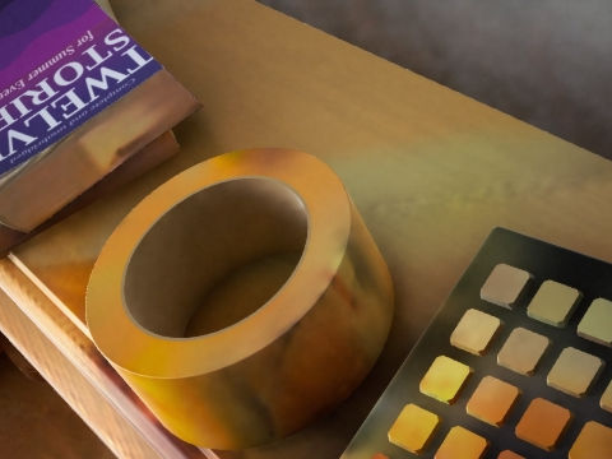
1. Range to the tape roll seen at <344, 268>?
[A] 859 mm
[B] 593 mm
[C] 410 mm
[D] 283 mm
C
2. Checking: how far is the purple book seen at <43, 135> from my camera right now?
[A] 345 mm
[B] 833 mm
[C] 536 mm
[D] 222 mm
C
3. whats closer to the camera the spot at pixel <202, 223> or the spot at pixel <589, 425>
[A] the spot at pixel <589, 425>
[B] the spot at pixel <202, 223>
A
